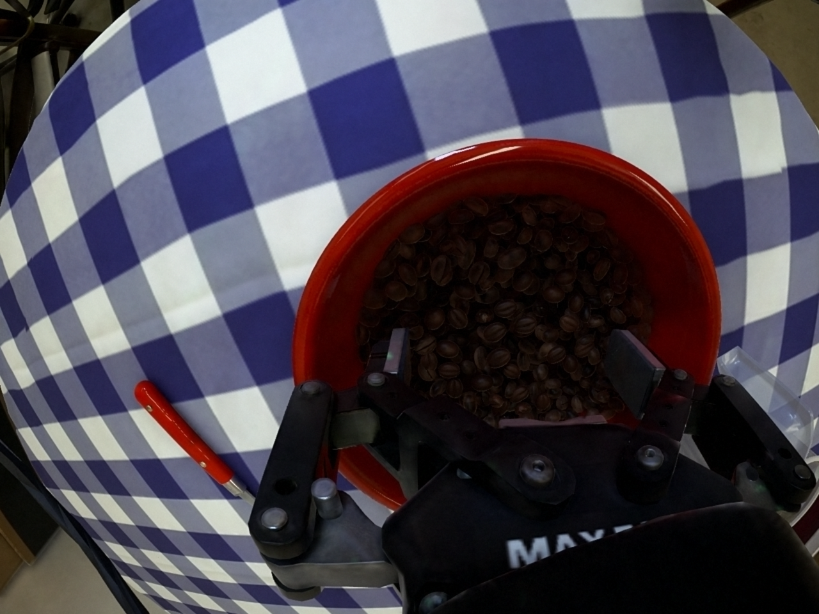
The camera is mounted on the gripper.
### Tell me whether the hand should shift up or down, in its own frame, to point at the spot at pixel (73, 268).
up

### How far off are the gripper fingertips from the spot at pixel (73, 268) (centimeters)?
26.0 cm

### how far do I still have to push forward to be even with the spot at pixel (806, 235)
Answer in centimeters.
1.3 cm

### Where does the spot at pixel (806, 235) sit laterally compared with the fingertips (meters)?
right: 0.199 m

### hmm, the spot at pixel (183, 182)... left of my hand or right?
left

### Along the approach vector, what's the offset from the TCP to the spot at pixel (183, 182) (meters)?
0.011 m

